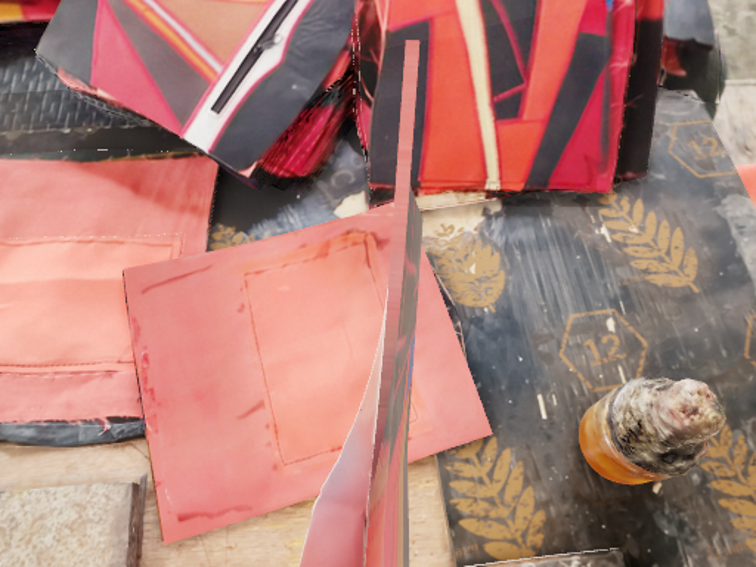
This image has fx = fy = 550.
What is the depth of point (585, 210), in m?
0.503
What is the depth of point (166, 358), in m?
0.420
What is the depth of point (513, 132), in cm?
48.6
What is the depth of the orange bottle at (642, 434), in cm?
35.2
